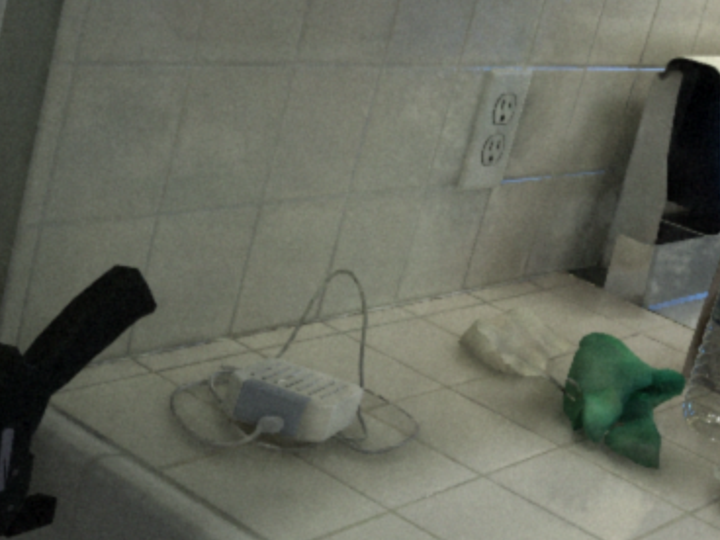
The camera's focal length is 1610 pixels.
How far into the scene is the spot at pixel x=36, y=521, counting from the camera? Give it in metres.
1.01 metres
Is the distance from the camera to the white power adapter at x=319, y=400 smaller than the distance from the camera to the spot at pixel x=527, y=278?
yes
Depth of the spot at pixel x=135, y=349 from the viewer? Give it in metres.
1.19 metres
